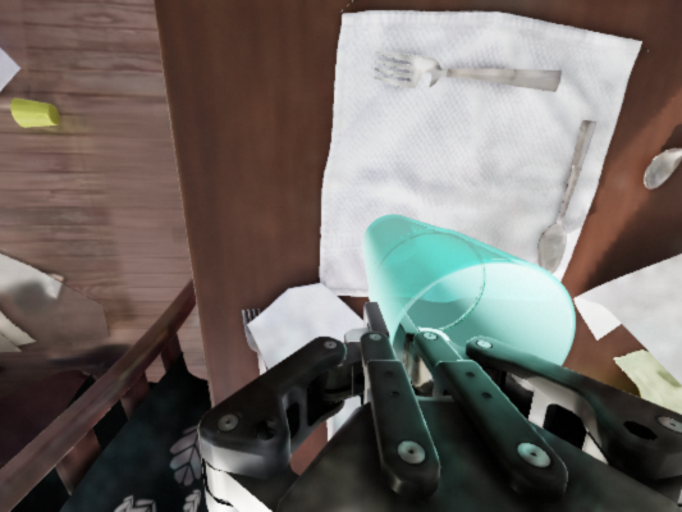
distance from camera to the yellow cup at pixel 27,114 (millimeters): 794
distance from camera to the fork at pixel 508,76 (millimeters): 295
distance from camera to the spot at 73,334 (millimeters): 1069
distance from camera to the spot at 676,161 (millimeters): 354
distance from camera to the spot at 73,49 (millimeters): 819
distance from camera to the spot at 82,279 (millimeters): 1023
